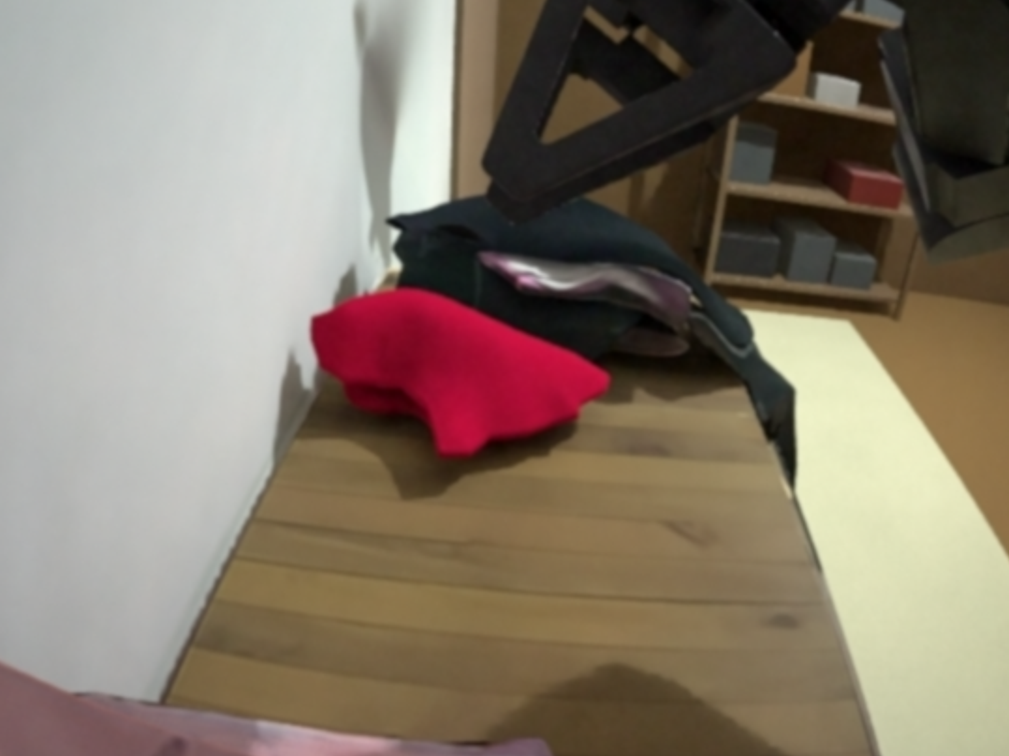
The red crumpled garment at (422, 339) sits 665 mm from the camera.
